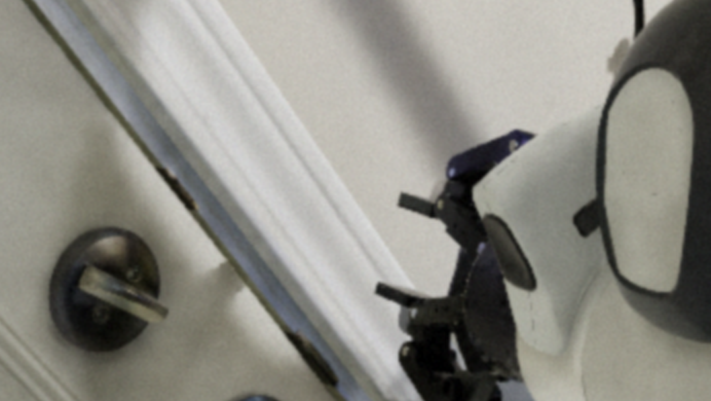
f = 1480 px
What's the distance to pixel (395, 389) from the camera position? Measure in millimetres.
About 856 millimetres.
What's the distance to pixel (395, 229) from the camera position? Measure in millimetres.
About 853 millimetres.
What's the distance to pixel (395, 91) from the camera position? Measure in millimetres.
About 838 millimetres.
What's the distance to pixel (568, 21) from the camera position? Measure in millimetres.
About 941 millimetres.
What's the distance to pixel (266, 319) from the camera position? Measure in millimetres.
About 802 millimetres.
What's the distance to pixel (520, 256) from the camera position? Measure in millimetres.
About 534 millimetres.
